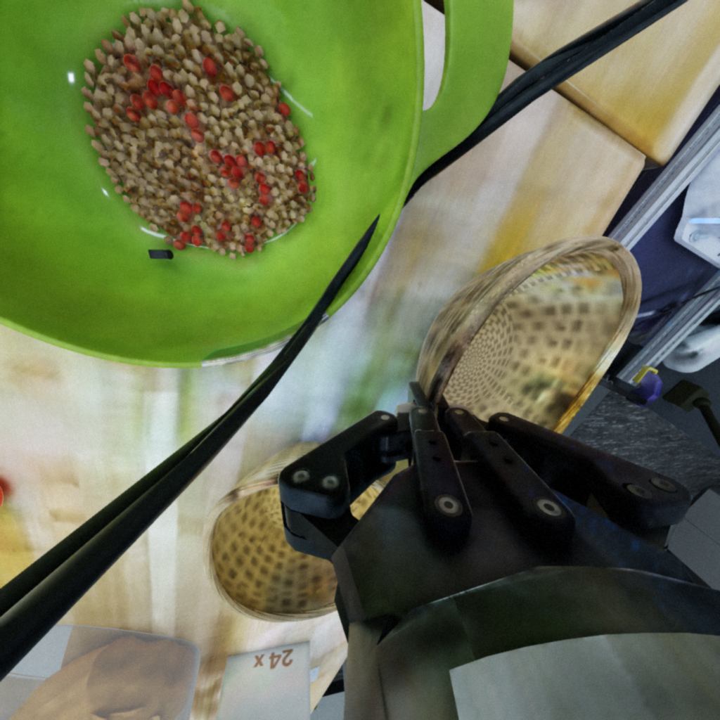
- depth reading for the wicker basket at pixel x=507, y=352: 0.237m
- spatial distance the small beige pellets at pixel x=182, y=124 to the wicker basket at pixel x=507, y=352: 0.276m
- estimated depth of the small beige pellets at pixel x=182, y=124: 0.134m
- the spot at pixel x=15, y=69 depth: 0.110m
- distance between the spot at pixel x=138, y=394 and the spot at pixel x=485, y=330: 0.285m
- the spot at pixel x=485, y=330 depth from viewpoint: 0.207m
